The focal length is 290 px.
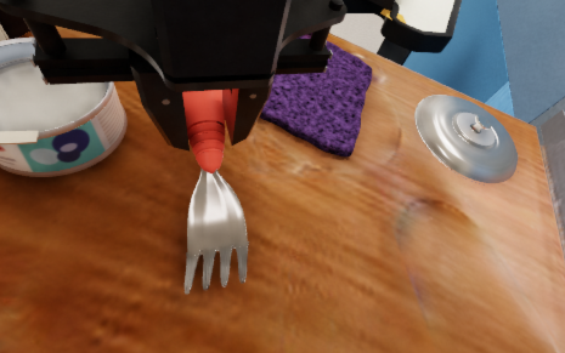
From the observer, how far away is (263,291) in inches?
5.62

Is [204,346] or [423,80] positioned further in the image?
[423,80]

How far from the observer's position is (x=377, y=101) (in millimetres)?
235

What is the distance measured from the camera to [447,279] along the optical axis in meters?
0.17

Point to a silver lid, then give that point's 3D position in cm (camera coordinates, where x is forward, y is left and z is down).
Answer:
(464, 142), at (21.9, -14.2, -2.7)

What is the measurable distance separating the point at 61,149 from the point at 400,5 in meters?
0.42

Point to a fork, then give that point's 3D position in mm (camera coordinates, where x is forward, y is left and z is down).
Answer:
(220, 209), at (138, 28, 15)

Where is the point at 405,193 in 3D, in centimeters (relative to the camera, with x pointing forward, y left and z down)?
(19.2, -8.3, 1.1)

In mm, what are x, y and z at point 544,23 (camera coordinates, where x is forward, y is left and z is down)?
(328, -316, -184)

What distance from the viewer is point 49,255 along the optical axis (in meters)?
0.13

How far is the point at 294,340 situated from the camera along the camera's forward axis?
13.5 cm

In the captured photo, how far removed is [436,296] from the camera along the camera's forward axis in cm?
15.9

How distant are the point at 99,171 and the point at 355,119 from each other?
163 mm

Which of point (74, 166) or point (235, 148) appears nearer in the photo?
point (74, 166)

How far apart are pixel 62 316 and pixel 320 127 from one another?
0.16 metres

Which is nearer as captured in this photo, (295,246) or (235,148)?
(295,246)

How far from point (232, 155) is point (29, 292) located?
0.357 feet

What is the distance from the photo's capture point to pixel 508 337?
15.5 centimetres

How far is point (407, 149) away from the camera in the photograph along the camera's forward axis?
0.700 feet
